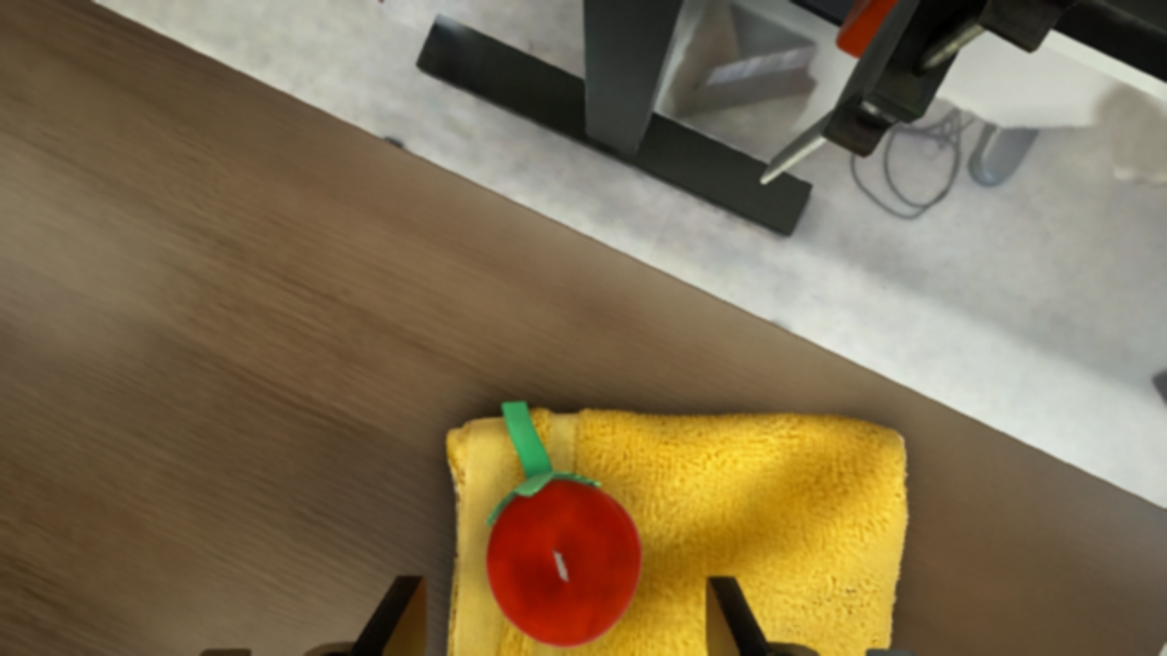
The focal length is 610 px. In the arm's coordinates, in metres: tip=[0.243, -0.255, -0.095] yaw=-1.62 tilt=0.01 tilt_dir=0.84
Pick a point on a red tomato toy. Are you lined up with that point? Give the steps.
Red tomato toy: at (549, 545)
Spot straight below the gripper: (567, 584)
Offset right in the picture ≈ -0.005 m
Offset up in the picture ≈ 0.010 m
Picture right, in the arm's axes = (cos(yaw), sin(yaw)) = (cos(-1.62), sin(-1.62)) = (-0.049, -0.999)
Picture up, in the arm's axes = (-sin(yaw), cos(yaw)) = (0.999, -0.049)
Move = offset right × picture right + offset up × picture up = -0.005 × (-0.049, -0.999) + 0.010 × (0.999, -0.049) = (0.010, 0.005) m
New position = tip + move = (0.243, -0.255) + (0.010, 0.005) = (0.253, -0.250) m
Distance to move = √(0.010² + 0.005²) = 0.011 m
Lined up (within 0.02 m)? 0.011 < 0.02, so yes
